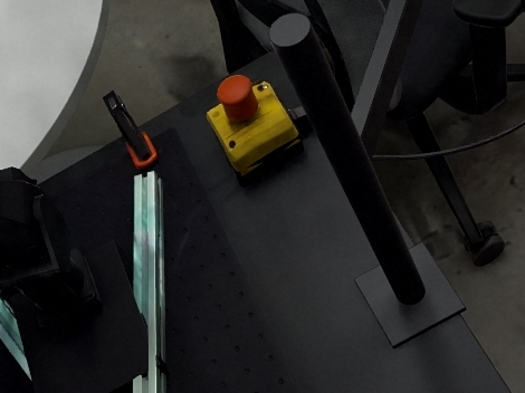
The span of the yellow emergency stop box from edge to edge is 82 mm.
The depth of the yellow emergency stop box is 980 mm.
